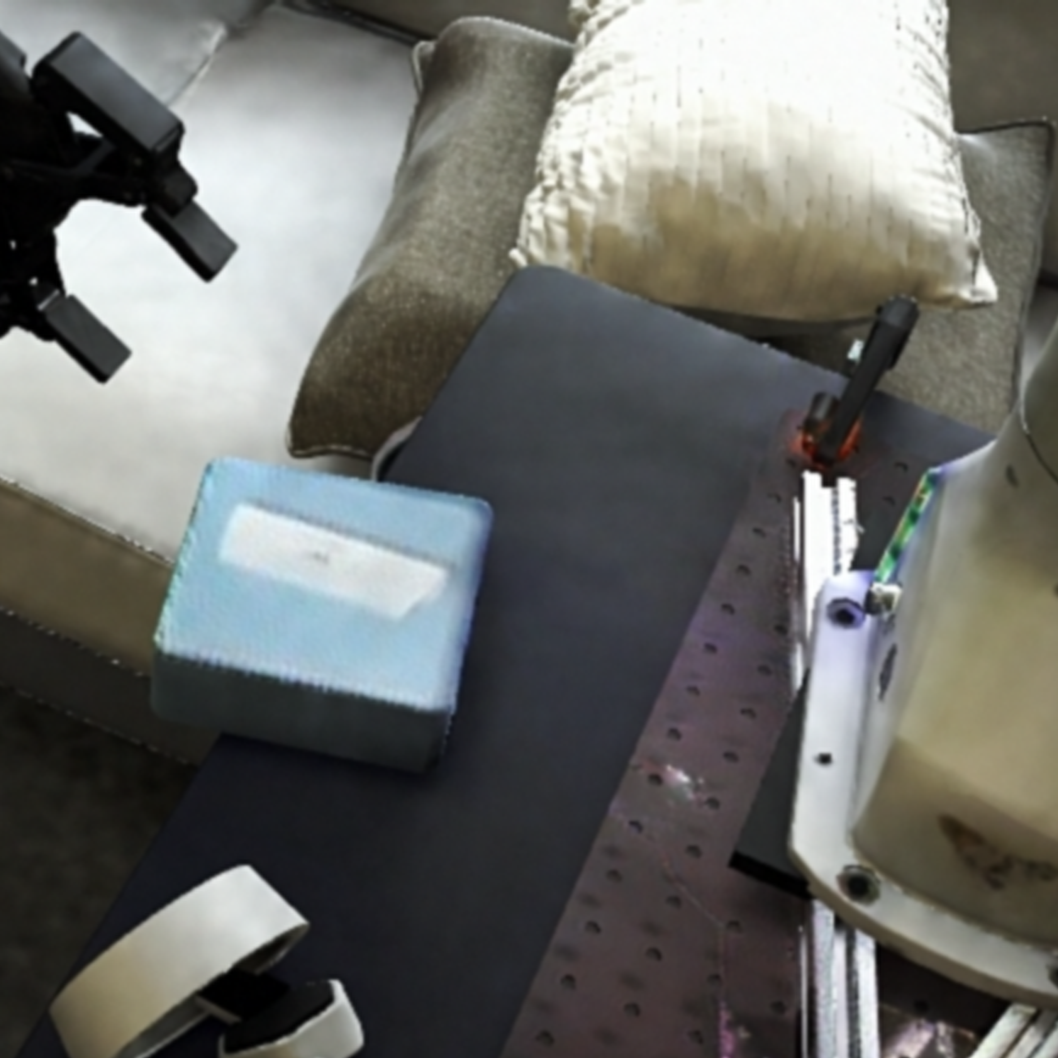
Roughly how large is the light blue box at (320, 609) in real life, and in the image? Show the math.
True size ≈ 12.0 cm
Edges: (173, 579), (467, 640)
Size in pixels = sqrt((467 - 173)^2 + (640 - 579)^2) = 300 px
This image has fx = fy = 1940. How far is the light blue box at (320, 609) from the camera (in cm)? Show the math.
Distance from the camera = focal length * true size / size in pixels = 1940 * 12.0 / 300 = 77.6 cm
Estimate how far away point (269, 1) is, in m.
1.800
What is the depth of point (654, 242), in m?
1.132
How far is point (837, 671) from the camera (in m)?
0.779
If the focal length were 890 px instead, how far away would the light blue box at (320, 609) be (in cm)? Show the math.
Distance from the camera = focal length * true size / size in pixels = 890 * 12.0 / 300 = 35.6 cm
